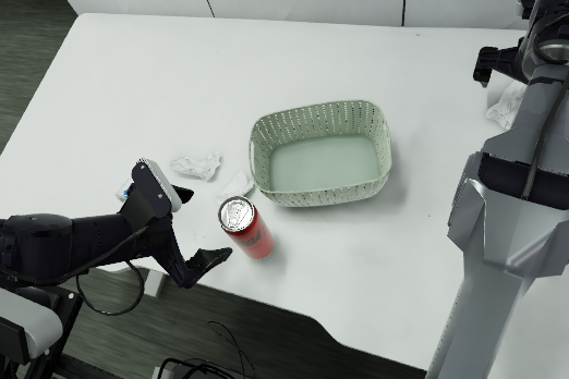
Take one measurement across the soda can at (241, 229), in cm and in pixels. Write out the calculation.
True span ≈ 5.4 cm
Edges: (230, 238), (261, 217)
Apparent span = √((261 − 230)² + (238 − 217)²) = 37 px
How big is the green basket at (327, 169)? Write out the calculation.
True span ≈ 22.0 cm
Edges: (249, 166), (391, 142)
Apparent span = √((391 − 249)² + (166 − 142)²) = 144 px
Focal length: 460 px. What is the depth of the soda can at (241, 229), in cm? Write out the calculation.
Depth = focal length × true span / apparent span = 460 × 5.4 / 37 = 67.1 cm
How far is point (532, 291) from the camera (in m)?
0.628
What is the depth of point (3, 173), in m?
1.018
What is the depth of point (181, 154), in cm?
87.7
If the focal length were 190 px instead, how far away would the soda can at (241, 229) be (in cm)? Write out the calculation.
Depth = focal length × true span / apparent span = 190 × 5.4 / 37 = 27.7 cm
